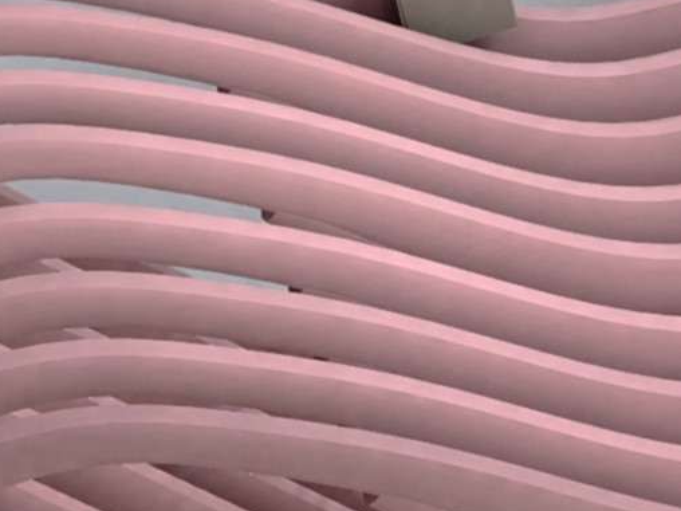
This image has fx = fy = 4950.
Input: Is point (601,137) out past 40cm from the camera? (yes/no)
Output: yes
Input: Can you tell how far point (452,467) is from the camera? (in cm)
Output: 78.4cm
Input: How much distance separates the camera from point (583,161)? (in cm)
Output: 90.1cm
Input: How far from the camera would you say point (515,397) is? (in cm)
Output: 82.9cm
Input: Quick one: depth of point (430,208)? (in cm)
Output: 85.2cm
Input: What's the z-distance of point (610,408) from the camera? (in cm)
Output: 83.5cm
Input: Could you estimate how far point (558,470) is from the camera? (in cm)
Output: 81.4cm
Input: Please compute the straight-line distance between point (610,408) and point (601,137). (in cm)
Output: 8.1cm
